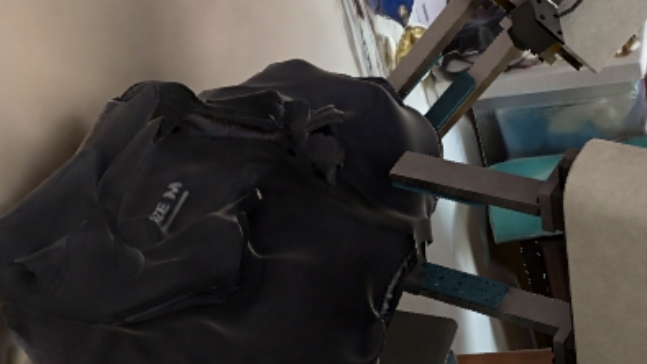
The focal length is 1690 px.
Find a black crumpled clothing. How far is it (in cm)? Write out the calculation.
Position in the image: (150, 317)
Opposite edges: (39, 185), (398, 302)
Apparent size = sqrt((398 - 39)^2 + (302 - 185)^2) = 378 px
Real size ≈ 19.9 cm
Distance from the camera = focal length * real size / apparent size = 1690 * 19.9 / 378 = 89.0 cm
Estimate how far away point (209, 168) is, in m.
0.93
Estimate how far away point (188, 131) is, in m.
0.97
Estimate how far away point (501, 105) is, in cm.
180.0
